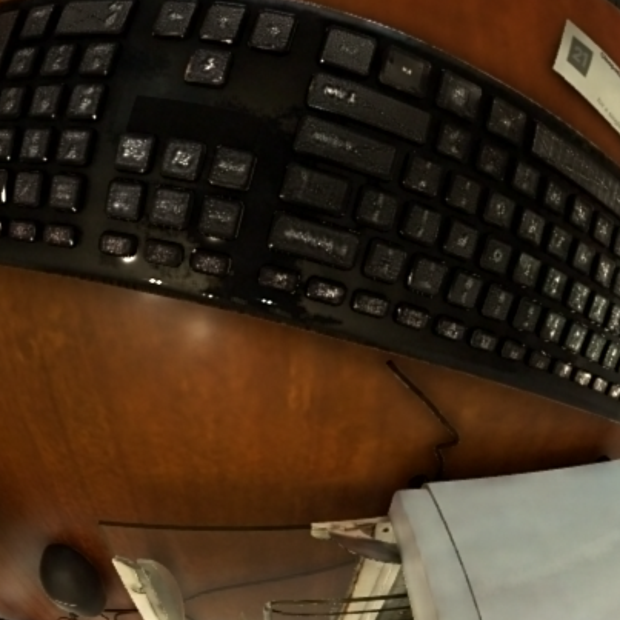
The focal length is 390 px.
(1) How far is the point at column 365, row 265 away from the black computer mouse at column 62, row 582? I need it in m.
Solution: About 0.32 meters.
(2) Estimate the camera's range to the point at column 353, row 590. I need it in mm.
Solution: About 221 millimeters.
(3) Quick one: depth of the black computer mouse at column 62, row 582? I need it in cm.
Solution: About 21 centimeters.
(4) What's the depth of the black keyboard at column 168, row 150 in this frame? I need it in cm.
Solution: About 13 centimeters.
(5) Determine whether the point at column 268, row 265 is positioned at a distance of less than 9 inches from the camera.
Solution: Yes.
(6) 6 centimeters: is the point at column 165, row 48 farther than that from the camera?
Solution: Yes.
